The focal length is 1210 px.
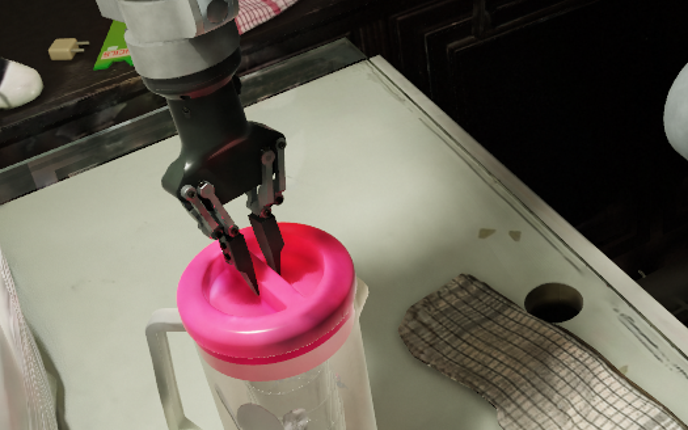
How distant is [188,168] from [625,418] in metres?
0.491

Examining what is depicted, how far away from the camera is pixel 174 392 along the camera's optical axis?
1.030 m

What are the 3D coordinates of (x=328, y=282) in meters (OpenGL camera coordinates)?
(-0.012, -0.050, -0.902)

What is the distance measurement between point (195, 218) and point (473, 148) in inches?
25.31

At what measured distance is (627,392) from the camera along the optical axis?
111.6 cm

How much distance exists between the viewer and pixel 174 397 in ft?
3.381

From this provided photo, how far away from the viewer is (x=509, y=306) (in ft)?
4.034

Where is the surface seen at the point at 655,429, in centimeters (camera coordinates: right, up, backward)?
(28.0, -19.2, -107.8)

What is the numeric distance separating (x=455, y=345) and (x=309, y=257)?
29.8 cm

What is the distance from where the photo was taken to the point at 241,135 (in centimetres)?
84.7

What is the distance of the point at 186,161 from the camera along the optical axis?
2.776 ft

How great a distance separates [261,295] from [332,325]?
6.4cm

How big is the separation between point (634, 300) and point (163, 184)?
56.5 cm

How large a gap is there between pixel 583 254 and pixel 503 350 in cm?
16.8

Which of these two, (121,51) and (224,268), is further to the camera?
(121,51)

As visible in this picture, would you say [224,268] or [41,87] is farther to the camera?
[41,87]

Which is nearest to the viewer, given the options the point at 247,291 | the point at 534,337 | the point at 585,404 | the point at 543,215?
the point at 247,291

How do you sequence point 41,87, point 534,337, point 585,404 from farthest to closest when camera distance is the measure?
point 41,87 > point 534,337 > point 585,404

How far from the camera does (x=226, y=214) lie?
86.4 centimetres

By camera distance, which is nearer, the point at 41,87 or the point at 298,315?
the point at 298,315

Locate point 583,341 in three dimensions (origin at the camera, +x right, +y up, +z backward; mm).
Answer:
(234, -124, -1176)

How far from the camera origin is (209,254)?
0.946 metres

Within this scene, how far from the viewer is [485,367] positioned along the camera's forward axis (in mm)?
1167
